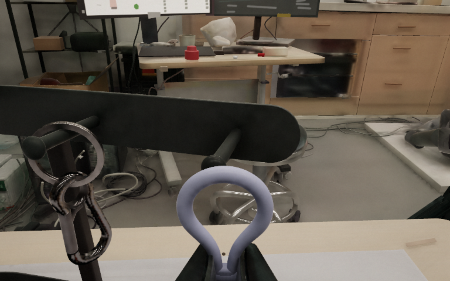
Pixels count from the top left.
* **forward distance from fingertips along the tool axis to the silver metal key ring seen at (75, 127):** 0.04 metres
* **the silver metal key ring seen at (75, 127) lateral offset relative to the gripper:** left: 0.06 metres
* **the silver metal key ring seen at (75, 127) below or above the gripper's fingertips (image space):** above
